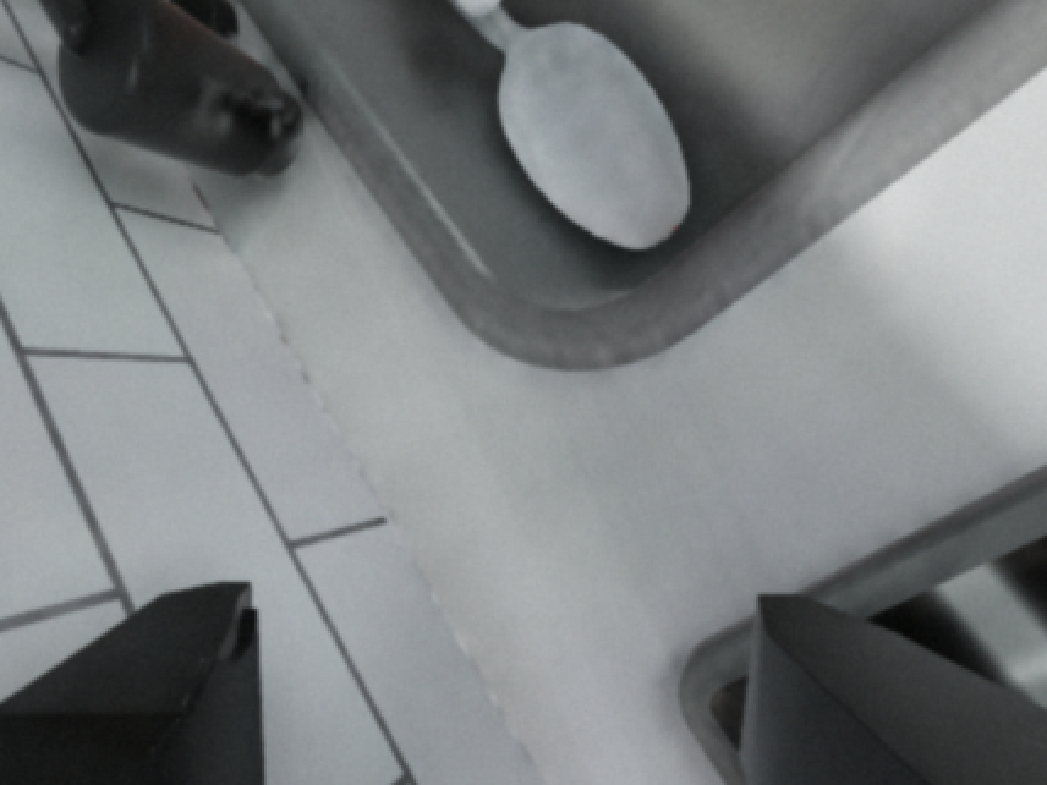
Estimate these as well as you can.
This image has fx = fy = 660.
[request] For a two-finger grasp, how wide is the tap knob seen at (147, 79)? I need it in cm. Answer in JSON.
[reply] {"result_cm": 3.0}
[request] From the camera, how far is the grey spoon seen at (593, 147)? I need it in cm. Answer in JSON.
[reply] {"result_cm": 17.9}
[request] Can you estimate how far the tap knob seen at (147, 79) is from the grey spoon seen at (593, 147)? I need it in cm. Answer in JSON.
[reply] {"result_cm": 11.1}
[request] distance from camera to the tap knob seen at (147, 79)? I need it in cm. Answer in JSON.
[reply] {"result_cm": 13.3}
